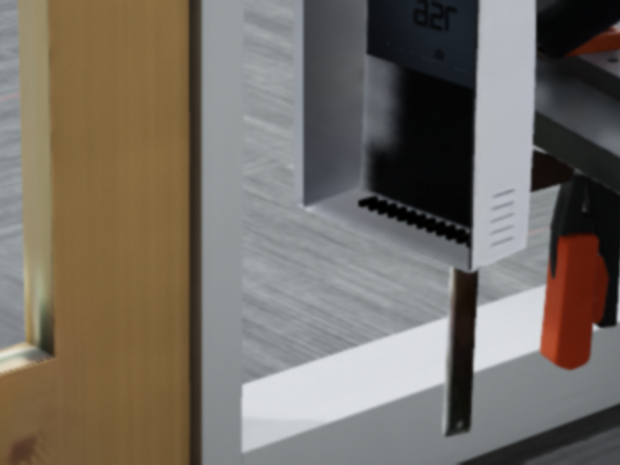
1. Which is closest to the camera between point (207, 444) and point (565, 212)?
That would be point (565, 212).
2. Which is closest to the camera between point (368, 102) and point (68, 372)?
That would be point (368, 102).
3. Distance of point (46, 268) from the lens? Report lengths in metres.
Its depth is about 2.73m.
4. What depth does the camera see point (65, 8) at? Report lengths in metres.
Approximately 2.64m.
5. Determine the distance from point (565, 212) to point (65, 8). Report lengths in metres.
About 1.11m.
